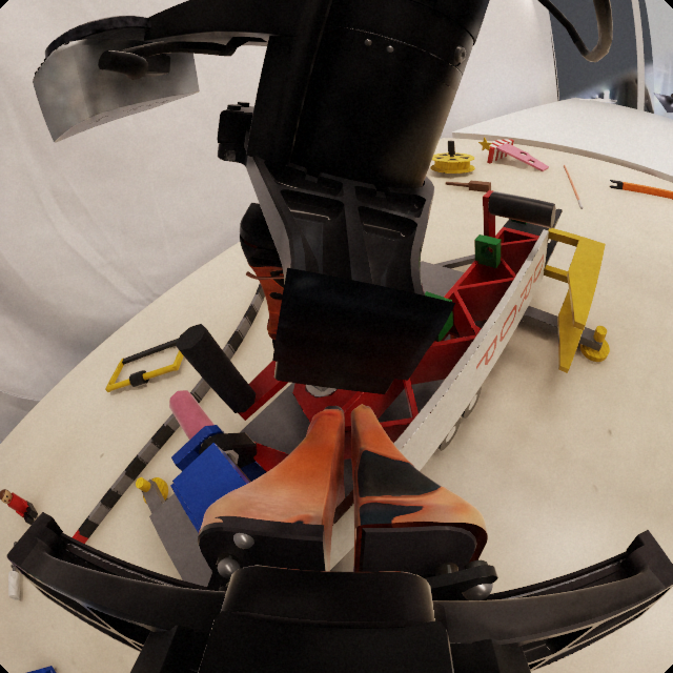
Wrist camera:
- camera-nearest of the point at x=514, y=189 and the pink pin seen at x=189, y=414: pink pin seen at x=189, y=414
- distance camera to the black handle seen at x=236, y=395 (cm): 13.6
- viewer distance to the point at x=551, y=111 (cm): 79.4
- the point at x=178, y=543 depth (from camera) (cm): 15.2
